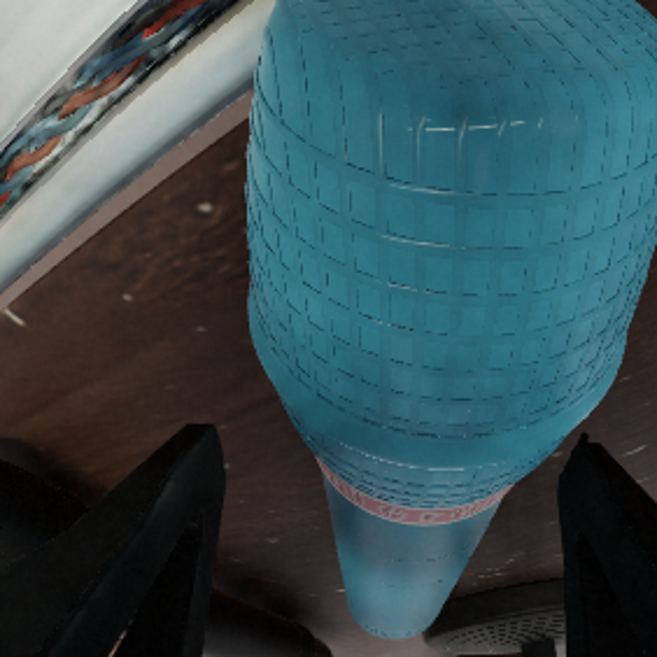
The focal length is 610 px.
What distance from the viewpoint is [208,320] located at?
118 millimetres

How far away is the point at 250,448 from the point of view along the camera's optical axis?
0.509ft

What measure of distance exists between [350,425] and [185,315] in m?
0.066

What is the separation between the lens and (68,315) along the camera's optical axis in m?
0.122

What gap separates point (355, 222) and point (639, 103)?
0.022 metres

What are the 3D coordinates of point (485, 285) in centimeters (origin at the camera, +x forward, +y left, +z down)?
(4.2, -1.1, -0.3)

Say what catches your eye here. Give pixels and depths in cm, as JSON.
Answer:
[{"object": "blue microphone", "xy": [460, 157], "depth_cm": 3.6}]

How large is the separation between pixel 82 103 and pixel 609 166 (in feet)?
0.245

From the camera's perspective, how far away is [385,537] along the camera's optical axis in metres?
0.098

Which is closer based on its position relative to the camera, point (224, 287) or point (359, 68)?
point (359, 68)

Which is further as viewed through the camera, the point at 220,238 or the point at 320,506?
the point at 320,506

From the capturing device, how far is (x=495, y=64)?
35 millimetres

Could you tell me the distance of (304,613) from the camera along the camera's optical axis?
0.290 metres

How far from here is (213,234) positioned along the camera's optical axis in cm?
10.0

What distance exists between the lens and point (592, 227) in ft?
0.130

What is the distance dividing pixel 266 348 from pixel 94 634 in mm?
39

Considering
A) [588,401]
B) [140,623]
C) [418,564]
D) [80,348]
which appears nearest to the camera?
[588,401]

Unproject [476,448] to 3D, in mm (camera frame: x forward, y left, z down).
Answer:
(57, -14, 12)
